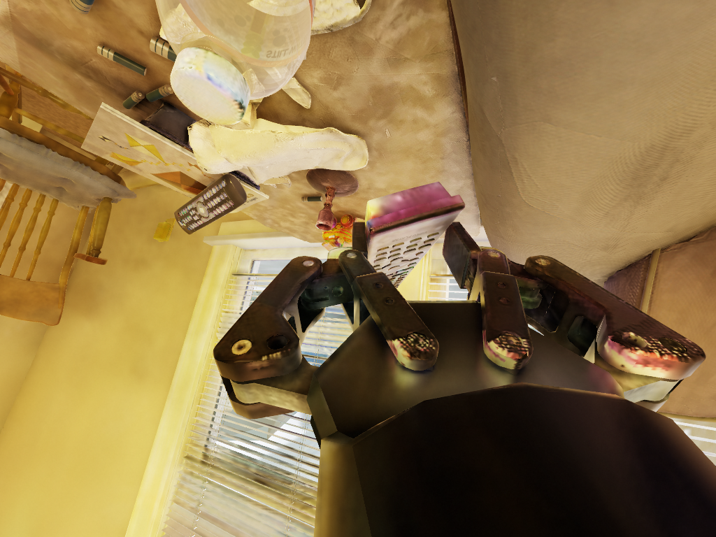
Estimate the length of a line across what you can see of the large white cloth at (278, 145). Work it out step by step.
Actual size ≈ 23.3 cm
Edge pixels: (190, 125), (366, 165)
Size in the image = √((366 − 190)² + (165 − 125)²) = 180 px
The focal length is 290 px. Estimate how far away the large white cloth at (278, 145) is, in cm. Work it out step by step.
Distance = focal length × actual size / size in the image = 290 × 23.3 / 180 = 37.5 cm
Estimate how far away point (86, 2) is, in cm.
27.0
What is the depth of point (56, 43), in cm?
33.4
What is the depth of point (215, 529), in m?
0.808
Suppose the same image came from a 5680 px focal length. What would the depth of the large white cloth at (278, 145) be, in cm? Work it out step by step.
Distance = focal length × actual size / size in the image = 5680 × 23.3 / 180 = 735.2 cm
